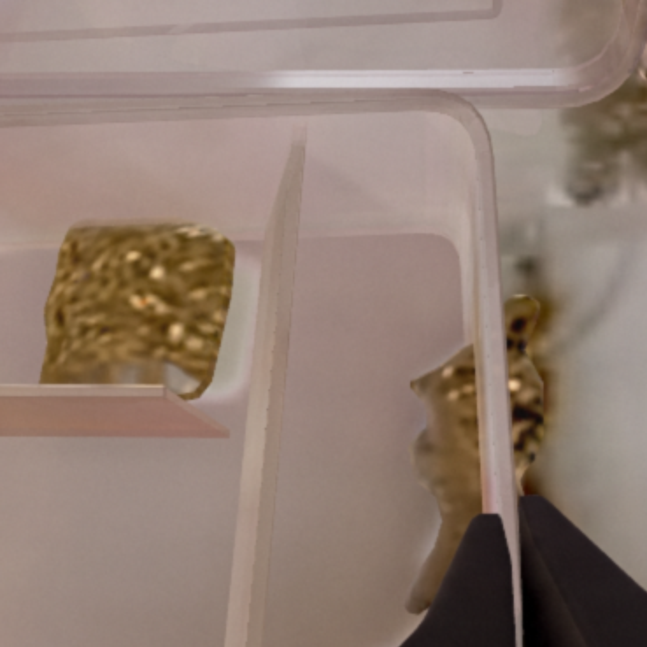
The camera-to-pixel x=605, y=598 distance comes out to 74 millimetres.
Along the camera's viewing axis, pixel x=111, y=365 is 152 millimetres out.
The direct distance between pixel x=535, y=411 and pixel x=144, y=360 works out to 60 millimetres.
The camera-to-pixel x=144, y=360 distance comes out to 152 millimetres.
